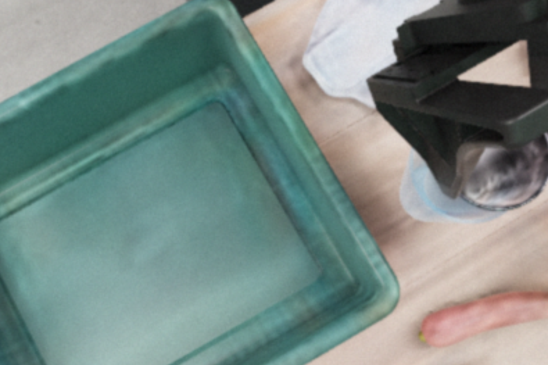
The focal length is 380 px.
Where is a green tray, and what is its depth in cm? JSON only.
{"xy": [22, 317], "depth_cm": 33.6}
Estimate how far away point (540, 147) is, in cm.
23.7
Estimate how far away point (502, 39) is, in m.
0.128
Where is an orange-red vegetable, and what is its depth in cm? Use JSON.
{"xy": [493, 315], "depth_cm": 31.6}
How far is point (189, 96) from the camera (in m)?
0.355
